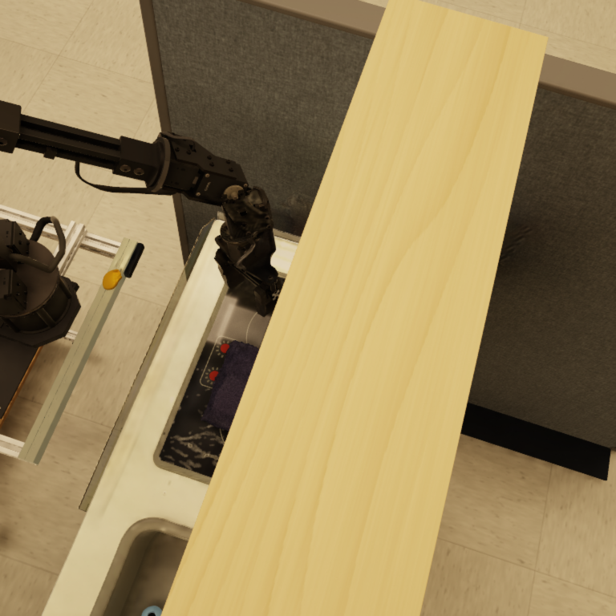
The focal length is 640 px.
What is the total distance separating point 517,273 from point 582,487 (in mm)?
683

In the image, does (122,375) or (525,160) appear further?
(122,375)

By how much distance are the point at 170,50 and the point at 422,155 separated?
21.37 inches

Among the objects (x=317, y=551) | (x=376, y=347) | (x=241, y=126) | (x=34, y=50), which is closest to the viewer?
(x=317, y=551)

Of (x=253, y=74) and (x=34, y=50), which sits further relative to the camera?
(x=34, y=50)

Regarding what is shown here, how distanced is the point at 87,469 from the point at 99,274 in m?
0.461

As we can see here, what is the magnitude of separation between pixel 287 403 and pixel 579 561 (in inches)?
50.70

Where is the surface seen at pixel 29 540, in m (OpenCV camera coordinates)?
(-0.568, 0.473, 1.312)

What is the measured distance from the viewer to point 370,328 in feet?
1.135

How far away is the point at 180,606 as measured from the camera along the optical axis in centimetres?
28.8

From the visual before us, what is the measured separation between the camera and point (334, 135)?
2.819 ft

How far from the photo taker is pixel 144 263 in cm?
157.0

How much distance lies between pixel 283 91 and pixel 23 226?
409 millimetres

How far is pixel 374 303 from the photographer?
0.352 meters

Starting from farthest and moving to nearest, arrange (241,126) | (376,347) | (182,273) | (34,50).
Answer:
1. (34,50)
2. (241,126)
3. (182,273)
4. (376,347)

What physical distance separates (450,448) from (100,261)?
138.0cm

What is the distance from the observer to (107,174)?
166.1cm

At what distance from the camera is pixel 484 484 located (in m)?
1.414

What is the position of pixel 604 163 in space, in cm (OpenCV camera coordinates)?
(35.0, -17.1, 76.1)

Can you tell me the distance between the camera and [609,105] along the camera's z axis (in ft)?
2.262

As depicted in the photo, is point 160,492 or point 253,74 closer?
point 160,492

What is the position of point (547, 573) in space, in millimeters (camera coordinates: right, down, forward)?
(502, 556, 1351)

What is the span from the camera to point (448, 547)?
4.457ft
